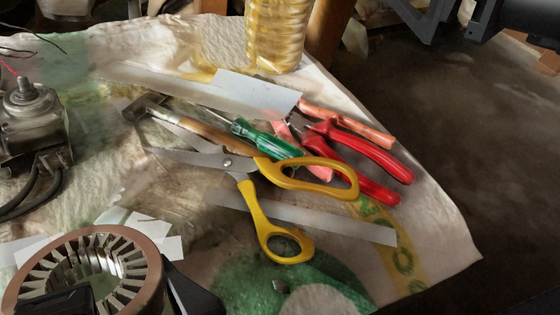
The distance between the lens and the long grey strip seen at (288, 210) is 0.389 m.
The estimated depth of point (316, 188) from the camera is 0.375 m.
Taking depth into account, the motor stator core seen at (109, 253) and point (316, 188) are 0.195 m apart.
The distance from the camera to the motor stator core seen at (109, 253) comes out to 0.249 m.
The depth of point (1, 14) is 0.982 m.
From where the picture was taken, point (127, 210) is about 0.356 m away.
